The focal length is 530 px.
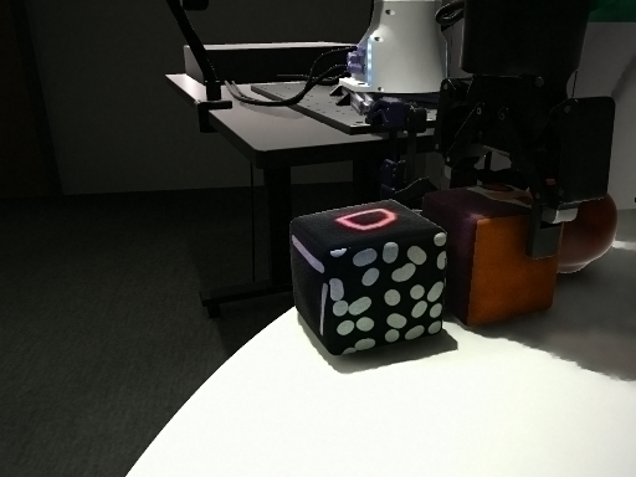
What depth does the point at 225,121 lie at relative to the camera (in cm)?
88.5

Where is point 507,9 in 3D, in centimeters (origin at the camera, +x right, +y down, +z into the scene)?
(11.0, -13.3, 30.8)

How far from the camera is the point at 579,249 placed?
41.6 cm

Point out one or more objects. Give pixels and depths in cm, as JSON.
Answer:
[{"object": "black cube", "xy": [347, 266], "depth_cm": 31.4}]

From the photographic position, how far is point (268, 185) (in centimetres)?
171.2

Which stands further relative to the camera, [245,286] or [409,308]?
[245,286]

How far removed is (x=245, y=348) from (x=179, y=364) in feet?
4.340

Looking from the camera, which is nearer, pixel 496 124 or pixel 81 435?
pixel 496 124

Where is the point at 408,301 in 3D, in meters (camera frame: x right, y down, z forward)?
(0.057, 0.040, 0.337)

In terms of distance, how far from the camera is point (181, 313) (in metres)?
1.865

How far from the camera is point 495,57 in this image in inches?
12.63

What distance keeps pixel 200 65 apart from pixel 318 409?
0.804 m

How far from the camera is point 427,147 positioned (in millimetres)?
757

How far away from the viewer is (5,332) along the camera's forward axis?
176.7cm

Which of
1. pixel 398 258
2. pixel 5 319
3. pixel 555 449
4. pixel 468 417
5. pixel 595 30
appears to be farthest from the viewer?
pixel 5 319

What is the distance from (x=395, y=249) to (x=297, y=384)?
0.100m

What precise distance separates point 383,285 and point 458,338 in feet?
0.245

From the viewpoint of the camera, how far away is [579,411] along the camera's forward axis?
29.0 centimetres
